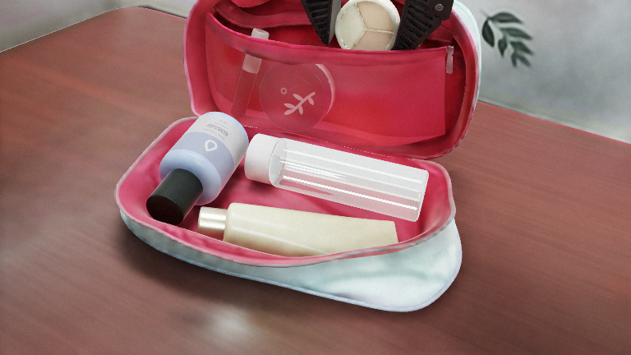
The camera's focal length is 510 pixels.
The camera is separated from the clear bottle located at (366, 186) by 34.9 centimetres.
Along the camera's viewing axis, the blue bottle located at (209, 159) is 34.4 centimetres out.
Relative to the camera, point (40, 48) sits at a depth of 56.1 centimetres.
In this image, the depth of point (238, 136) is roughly 37.8 centimetres.
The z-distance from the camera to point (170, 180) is 33.1 centimetres.
